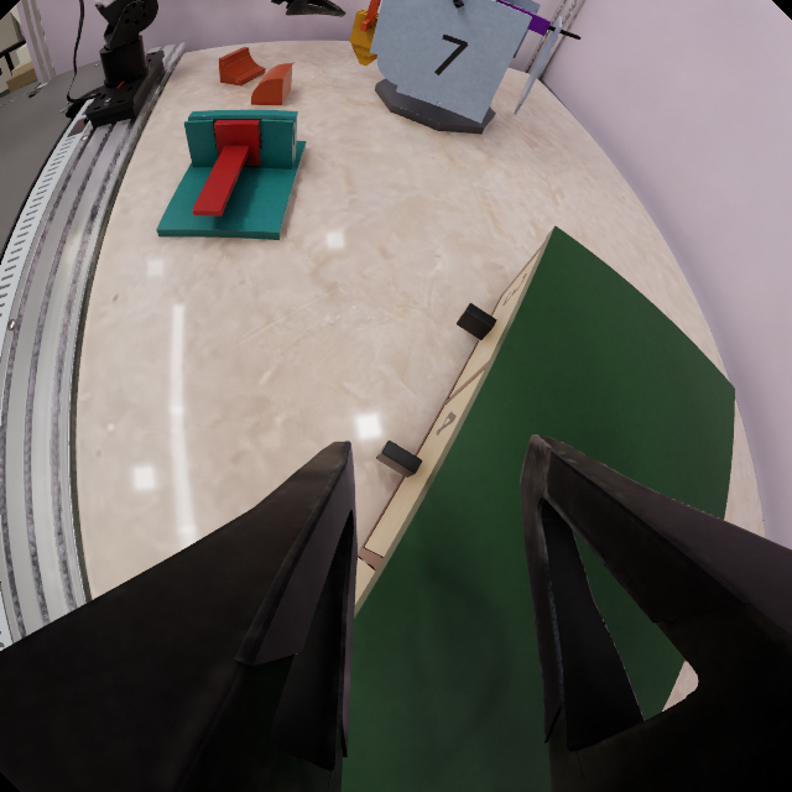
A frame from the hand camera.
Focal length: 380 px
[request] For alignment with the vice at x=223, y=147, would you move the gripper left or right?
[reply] Left
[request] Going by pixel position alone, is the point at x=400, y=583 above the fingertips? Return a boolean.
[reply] False
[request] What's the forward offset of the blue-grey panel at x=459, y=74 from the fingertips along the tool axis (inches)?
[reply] About 13.8 in
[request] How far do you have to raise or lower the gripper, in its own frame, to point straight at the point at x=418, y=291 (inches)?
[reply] Down: 0.7 in
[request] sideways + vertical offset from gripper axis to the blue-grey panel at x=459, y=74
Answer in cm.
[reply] Right: 5.6 cm, up: 20.1 cm
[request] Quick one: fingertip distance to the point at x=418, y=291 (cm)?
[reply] About 23.3 cm
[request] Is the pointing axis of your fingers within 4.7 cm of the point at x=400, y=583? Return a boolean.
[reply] False
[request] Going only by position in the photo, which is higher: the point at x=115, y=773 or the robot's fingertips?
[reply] The robot's fingertips
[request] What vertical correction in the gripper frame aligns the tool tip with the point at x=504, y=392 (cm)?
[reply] Down: 3.0 cm
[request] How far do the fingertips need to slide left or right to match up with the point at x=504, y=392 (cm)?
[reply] Right: 4.0 cm
